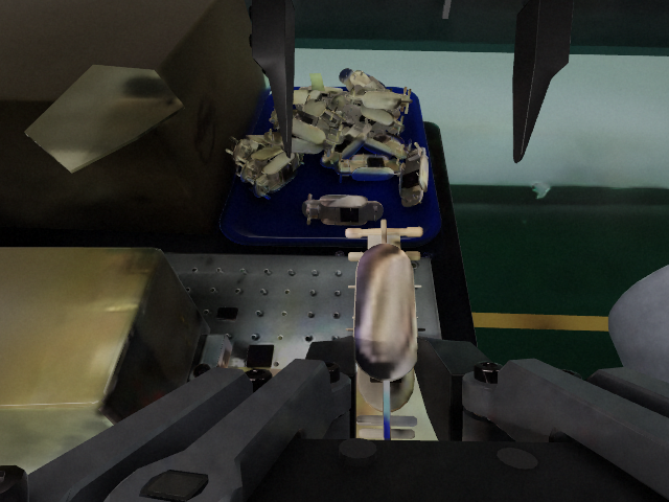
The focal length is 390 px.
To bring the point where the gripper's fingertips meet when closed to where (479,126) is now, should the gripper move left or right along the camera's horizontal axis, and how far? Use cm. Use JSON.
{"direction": "right", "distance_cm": 67.7}

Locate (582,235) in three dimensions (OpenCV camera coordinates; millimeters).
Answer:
(899, -55, 1389)

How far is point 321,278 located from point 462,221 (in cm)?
116.7

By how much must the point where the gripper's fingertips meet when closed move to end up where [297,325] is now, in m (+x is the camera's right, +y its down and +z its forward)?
(-0.051, 0.035, 0.223)

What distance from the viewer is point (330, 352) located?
0.099 meters

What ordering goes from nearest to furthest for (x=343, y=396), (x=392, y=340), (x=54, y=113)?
(x=343, y=396)
(x=392, y=340)
(x=54, y=113)

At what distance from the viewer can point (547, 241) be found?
137.7 cm

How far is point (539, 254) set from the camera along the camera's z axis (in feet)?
4.388

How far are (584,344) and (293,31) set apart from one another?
126.5cm

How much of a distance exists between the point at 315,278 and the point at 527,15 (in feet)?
0.973

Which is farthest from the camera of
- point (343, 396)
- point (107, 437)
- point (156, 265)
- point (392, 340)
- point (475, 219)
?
point (475, 219)

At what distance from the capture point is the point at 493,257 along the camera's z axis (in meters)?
1.334

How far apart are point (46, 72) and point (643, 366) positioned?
1.723ft

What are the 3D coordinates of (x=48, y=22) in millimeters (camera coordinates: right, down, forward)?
(-299, -239, 428)

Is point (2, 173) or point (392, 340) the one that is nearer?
point (392, 340)

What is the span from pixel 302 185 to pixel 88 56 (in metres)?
0.247

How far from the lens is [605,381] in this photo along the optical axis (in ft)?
0.194

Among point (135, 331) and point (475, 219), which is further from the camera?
point (475, 219)

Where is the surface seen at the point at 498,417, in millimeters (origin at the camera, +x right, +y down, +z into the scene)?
(29, 29, 69)

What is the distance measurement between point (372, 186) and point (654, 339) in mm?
329

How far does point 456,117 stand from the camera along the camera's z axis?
1910 mm

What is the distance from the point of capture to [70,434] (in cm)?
22.1

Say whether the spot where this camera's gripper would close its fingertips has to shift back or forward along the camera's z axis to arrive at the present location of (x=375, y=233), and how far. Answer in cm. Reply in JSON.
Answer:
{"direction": "forward", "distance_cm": 2.1}

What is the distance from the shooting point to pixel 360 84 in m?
0.564

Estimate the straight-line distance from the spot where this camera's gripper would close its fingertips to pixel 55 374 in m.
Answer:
0.173

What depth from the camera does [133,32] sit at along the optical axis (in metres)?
0.407

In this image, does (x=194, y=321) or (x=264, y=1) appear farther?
(x=194, y=321)
